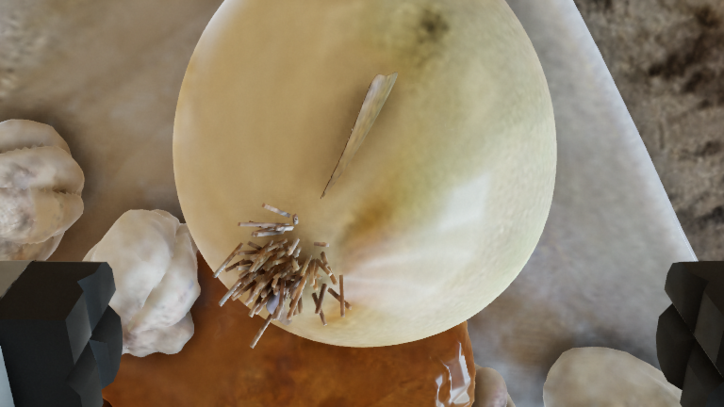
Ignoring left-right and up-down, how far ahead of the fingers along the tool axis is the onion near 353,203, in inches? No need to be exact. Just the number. 1
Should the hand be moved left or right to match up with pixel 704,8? right
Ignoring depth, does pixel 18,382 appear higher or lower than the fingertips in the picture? Lower
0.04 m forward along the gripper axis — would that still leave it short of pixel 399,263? No
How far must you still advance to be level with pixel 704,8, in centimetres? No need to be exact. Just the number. 12
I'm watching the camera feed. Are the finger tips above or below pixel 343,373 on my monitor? Above
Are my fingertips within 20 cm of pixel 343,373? Yes
